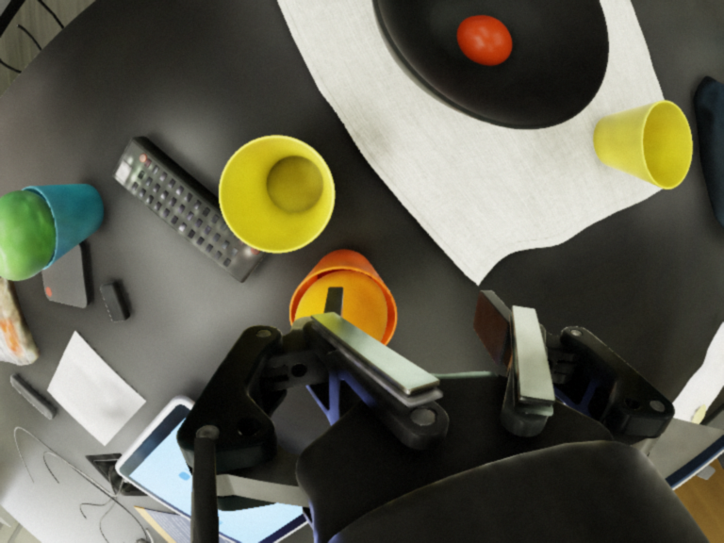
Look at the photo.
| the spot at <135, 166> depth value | 0.257 m |
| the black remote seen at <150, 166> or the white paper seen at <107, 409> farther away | the white paper |
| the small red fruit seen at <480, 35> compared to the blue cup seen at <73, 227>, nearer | the small red fruit |
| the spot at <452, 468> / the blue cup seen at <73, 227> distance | 0.342 m |
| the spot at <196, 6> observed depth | 0.228 m |
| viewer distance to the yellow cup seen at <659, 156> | 0.236 m |
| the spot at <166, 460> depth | 0.343 m |
